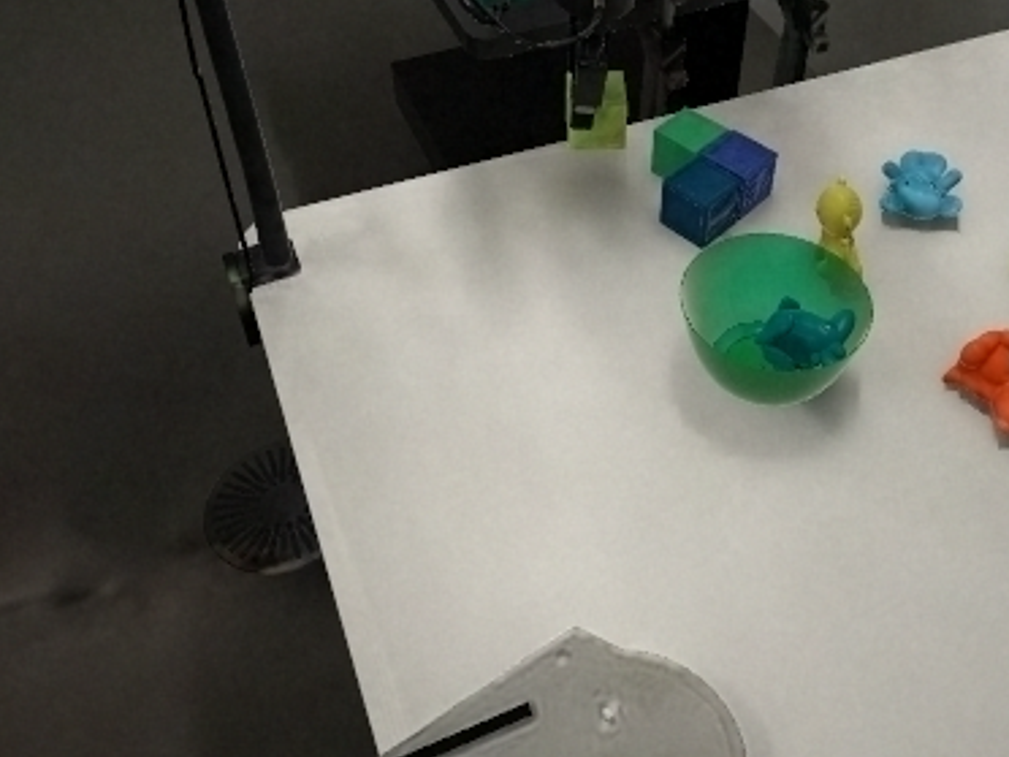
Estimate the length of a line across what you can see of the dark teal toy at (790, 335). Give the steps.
Real span ≈ 6.6 cm
Opposite edges: (762, 329), (843, 346)
Span in the image = sqrt((843 - 762)^2 + (346 - 329)^2) = 83 px
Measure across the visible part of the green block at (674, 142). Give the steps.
Real span ≈ 6.9 cm
Opposite edges: (651, 160), (707, 119)
Span in the image = sqrt((707 - 651)^2 + (160 - 119)^2) = 69 px
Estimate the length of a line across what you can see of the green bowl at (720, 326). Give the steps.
Real span ≈ 15.3 cm
Opposite edges: (705, 247), (835, 376)
Span in the image = sqrt((835 - 705)^2 + (376 - 247)^2) = 183 px
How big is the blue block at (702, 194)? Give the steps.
Real span ≈ 7.3 cm
Opposite edges: (678, 235), (719, 168)
Span in the image = sqrt((719 - 678)^2 + (235 - 168)^2) = 79 px
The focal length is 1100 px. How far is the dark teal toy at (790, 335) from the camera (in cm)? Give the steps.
Distance from the camera = focal length * real span / span in the image = 1100 * 6.6 / 83 = 87.5 cm
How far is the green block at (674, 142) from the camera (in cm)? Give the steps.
Distance from the camera = focal length * real span / span in the image = 1100 * 6.9 / 69 = 110.0 cm
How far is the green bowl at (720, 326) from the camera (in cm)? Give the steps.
Distance from the camera = focal length * real span / span in the image = 1100 * 15.3 / 183 = 92.0 cm
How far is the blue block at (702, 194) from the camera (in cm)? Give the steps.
Distance from the camera = focal length * real span / span in the image = 1100 * 7.3 / 79 = 101.6 cm
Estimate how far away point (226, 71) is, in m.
0.846
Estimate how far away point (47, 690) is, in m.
1.319
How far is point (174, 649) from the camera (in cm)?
136.0
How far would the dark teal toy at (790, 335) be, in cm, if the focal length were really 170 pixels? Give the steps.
Distance from the camera = focal length * real span / span in the image = 170 * 6.6 / 83 = 13.5 cm
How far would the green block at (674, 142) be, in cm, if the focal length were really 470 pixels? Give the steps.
Distance from the camera = focal length * real span / span in the image = 470 * 6.9 / 69 = 47.0 cm
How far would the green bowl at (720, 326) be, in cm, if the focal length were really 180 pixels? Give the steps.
Distance from the camera = focal length * real span / span in the image = 180 * 15.3 / 183 = 15.0 cm
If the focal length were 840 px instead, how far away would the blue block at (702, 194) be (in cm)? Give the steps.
Distance from the camera = focal length * real span / span in the image = 840 * 7.3 / 79 = 77.6 cm
